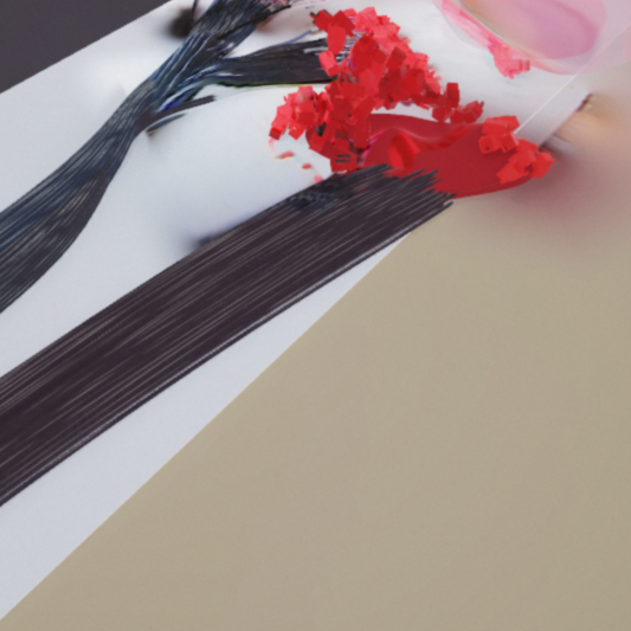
From where this photo was taken, how far away is the surface at (104, 356)? Answer in centimetres. Answer: 78.7 cm
In this image, is the surface at (297, 201) over 200 cm away from the camera? True or false? Answer: false
Does the gap between the lens and the surface at (117, 303) exceed 40 cm? True or false? Answer: true
Tell me the distance from the camera to the surface at (358, 229). Answer in centimetres. Answer: 92.8 cm
what depth is the surface at (6, 277) at
Answer in centimetres. Answer: 85.2 cm
Could you estimate how far the surface at (191, 306) is from the camera? Answer in centimetres. Answer: 83.7 cm
